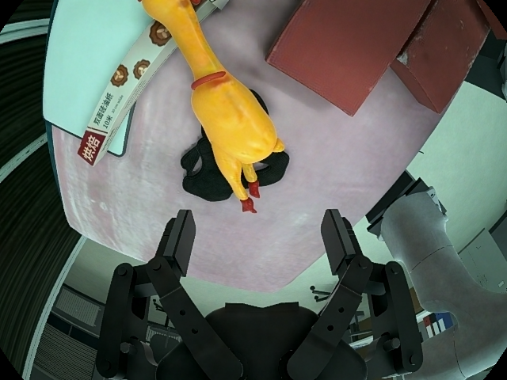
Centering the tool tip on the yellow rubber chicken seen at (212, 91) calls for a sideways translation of 0.04 m left.
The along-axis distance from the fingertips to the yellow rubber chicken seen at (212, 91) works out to 0.11 m.
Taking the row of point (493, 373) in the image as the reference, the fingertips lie above it.
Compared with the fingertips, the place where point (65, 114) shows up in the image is higher.
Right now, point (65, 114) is 0.39 m from the gripper tips.
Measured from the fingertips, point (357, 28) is 0.21 m away.
